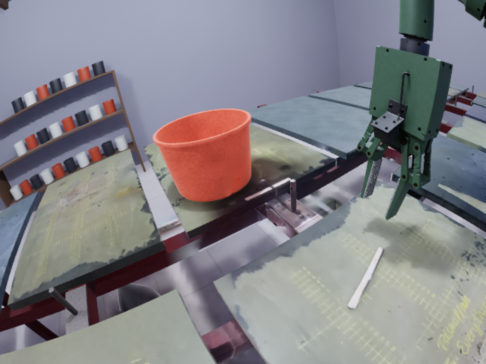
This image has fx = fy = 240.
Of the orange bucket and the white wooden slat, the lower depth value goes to the white wooden slat.
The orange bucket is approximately 0.183 m in width.
